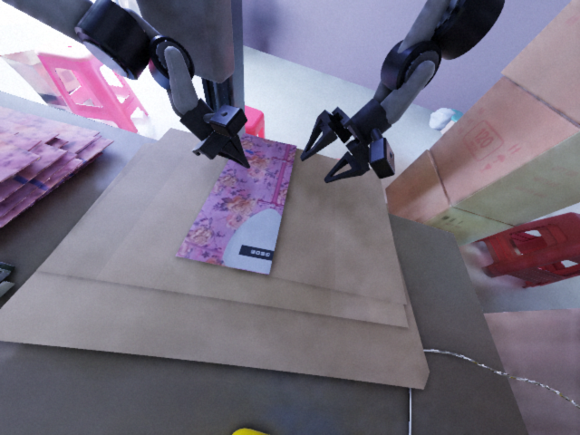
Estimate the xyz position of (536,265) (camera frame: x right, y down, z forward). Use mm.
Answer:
(1682, 331, 1169)

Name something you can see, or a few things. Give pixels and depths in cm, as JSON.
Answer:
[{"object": "carton", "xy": [536, 143], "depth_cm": 70.3}, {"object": "pink plastic stool", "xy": [50, 54], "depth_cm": 102.1}, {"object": "flat sheet", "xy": [154, 228], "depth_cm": 30.5}]

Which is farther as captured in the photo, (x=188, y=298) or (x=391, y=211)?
(x=391, y=211)

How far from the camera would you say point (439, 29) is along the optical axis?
0.679 feet

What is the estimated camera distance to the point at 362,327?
289mm

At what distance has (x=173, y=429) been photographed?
20.7 centimetres

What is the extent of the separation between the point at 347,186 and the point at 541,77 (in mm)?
1125

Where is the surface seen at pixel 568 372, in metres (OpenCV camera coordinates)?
(0.921, 0.511, 0.565)

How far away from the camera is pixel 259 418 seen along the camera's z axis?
0.23 m

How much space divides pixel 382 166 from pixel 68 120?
72.8 cm

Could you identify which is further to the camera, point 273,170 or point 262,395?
point 273,170

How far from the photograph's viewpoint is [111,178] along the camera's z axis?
0.36 metres

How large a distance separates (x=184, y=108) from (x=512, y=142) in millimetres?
1309

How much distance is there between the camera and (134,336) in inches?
8.97

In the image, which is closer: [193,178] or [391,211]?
[193,178]

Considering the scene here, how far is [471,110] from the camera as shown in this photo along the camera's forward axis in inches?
40.90

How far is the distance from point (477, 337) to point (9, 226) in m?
0.87

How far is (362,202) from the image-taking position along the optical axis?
0.44 meters
